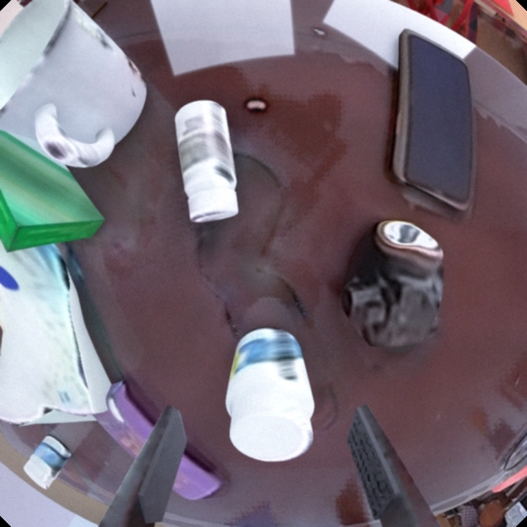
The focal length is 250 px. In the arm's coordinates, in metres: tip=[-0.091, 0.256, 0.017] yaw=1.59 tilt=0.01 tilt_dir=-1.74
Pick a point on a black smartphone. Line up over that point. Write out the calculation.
Black smartphone: at (444, 123)
Where the gripper would land: (267, 418)
Gap right in the image ≈ 0.133 m
Gap up in the image ≈ 0.174 m
Image right, in the arm's axes = (cos(yaw), sin(yaw)) = (cos(1.59), sin(1.59)) = (-0.019, 1.000)
Image up, in the arm's axes = (-sin(yaw), cos(yaw)) = (-1.000, -0.019)
Move = gap right × image right + gap up × image up = 0.133 × (-0.019, 1.000) + 0.174 × (-1.000, -0.019) = (-0.177, 0.130) m
Target = tip + move = (-0.091, 0.256) + (-0.177, 0.130) = (-0.268, 0.386) m
Length of the move = √((-0.177)² + 0.130²) = 0.220 m
Lined up before the move (within 0.02 m)? 0.220 ≥ 0.02, so no
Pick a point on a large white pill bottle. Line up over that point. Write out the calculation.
Large white pill bottle: at (282, 362)
Where the gripper would land: (267, 418)
Gap right in the image ≈ 0.007 m
Gap up in the image ≈ 0.023 m
Image right, in the arm's axes = (cos(yaw), sin(yaw)) = (cos(1.59), sin(1.59)) = (-0.019, 1.000)
Image up, in the arm's axes = (-sin(yaw), cos(yaw)) = (-1.000, -0.019)
Move = gap right × image right + gap up × image up = 0.007 × (-0.019, 1.000) + 0.023 × (-1.000, -0.019) = (-0.023, 0.007) m
Target = tip + move = (-0.091, 0.256) + (-0.023, 0.007) = (-0.114, 0.263) m
Length of the move = √((-0.023)² + 0.007²) = 0.024 m
Lined up before the move (within 0.02 m)? 0.024 ≥ 0.02, so no
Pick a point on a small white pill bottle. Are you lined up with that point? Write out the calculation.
Small white pill bottle: at (199, 173)
Where the gripper would land: (267, 418)
Gap right in the image ≈ -0.035 m
Gap up in the image ≈ 0.120 m
Image right, in the arm's axes = (cos(yaw), sin(yaw)) = (cos(1.59), sin(1.59)) = (-0.019, 1.000)
Image up, in the arm's axes = (-sin(yaw), cos(yaw)) = (-1.000, -0.019)
Move = gap right × image right + gap up × image up = -0.035 × (-0.019, 1.000) + 0.120 × (-1.000, -0.019) = (-0.119, -0.037) m
Target = tip + move = (-0.091, 0.256) + (-0.119, -0.037) = (-0.210, 0.219) m
Length of the move = √((-0.119)² + (-0.037)²) = 0.125 m
Lined up (within 0.02 m)? 0.125 ≥ 0.02, so no
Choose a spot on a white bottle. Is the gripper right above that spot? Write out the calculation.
White bottle: at (51, 449)
Where the gripper would land: (267, 418)
Gap right in the image ≈ -0.294 m
Gap up in the image ≈ -0.187 m
Image right, in the arm's axes = (cos(yaw), sin(yaw)) = (cos(1.59), sin(1.59)) = (-0.019, 1.000)
Image up, in the arm's axes = (-sin(yaw), cos(yaw)) = (-1.000, -0.019)
Move = gap right × image right + gap up × image up = -0.294 × (-0.019, 1.000) + (-0.187) × (-1.000, -0.019) = (0.193, -0.290) m
Target = tip + move = (-0.091, 0.256) + (0.193, -0.290) = (0.102, -0.034) m
Length of the move = √(0.193² + (-0.290)²) = 0.348 m
Lined up (within 0.02 m)? 0.348 ≥ 0.02, so no
